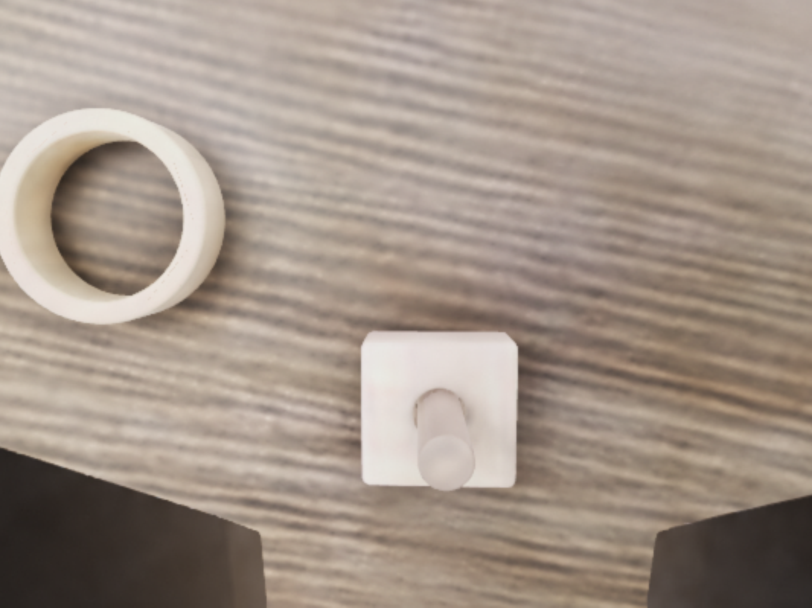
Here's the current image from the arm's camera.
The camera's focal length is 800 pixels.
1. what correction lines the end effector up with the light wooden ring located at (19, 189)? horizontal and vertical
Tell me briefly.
Slide 0.080 m to the left and 0.029 m up.
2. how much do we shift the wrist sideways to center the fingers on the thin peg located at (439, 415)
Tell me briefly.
Probably 0.001 m to the left.
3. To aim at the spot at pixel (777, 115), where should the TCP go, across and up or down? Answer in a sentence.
Move 0.069 m to the right and 0.039 m up to align with the spot at pixel (777, 115).
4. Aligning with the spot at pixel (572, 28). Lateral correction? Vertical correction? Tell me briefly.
I'd say 0.027 m to the right and 0.056 m up.
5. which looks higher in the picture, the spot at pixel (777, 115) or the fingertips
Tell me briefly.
The spot at pixel (777, 115) is higher in the picture.
